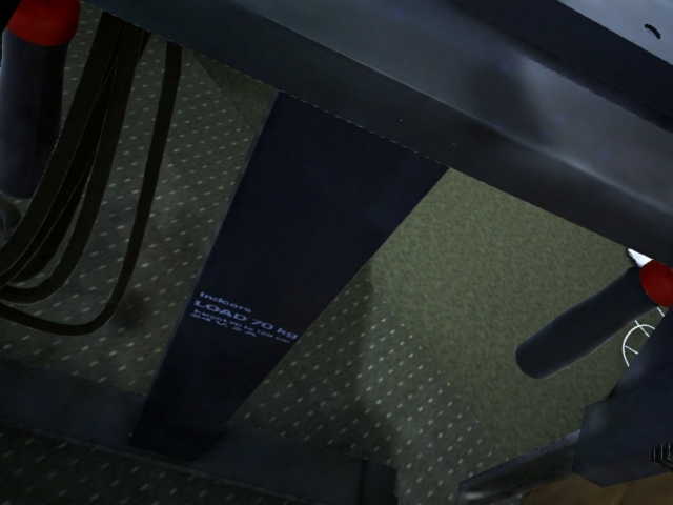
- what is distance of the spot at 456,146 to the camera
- approx. 13.6 centimeters
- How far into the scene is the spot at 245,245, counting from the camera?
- approx. 31.6 centimeters
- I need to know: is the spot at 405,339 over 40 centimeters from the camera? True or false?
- true
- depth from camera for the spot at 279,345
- approx. 40.9 centimeters
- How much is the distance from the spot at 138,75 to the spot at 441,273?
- approx. 68.1 centimeters
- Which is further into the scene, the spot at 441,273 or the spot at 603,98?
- the spot at 441,273
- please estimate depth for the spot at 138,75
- approx. 106.2 centimeters
